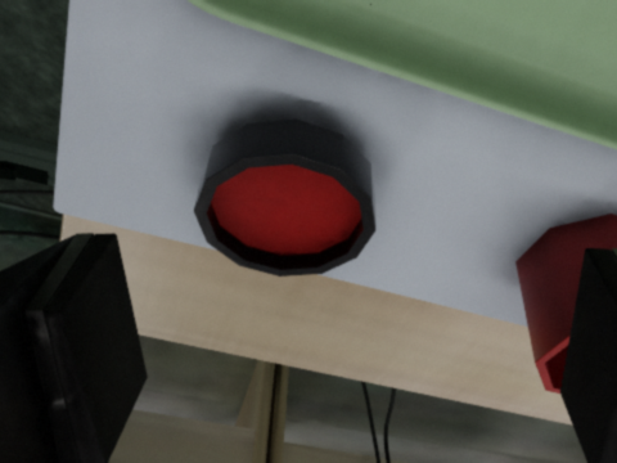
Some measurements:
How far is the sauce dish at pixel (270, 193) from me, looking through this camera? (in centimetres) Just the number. 19.0
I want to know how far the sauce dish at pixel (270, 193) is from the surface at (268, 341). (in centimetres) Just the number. 14.5
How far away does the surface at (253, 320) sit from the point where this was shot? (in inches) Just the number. 12.1
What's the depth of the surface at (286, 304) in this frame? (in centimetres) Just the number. 29.5
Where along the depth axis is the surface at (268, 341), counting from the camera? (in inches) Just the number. 12.6
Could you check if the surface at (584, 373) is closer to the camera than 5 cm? nope
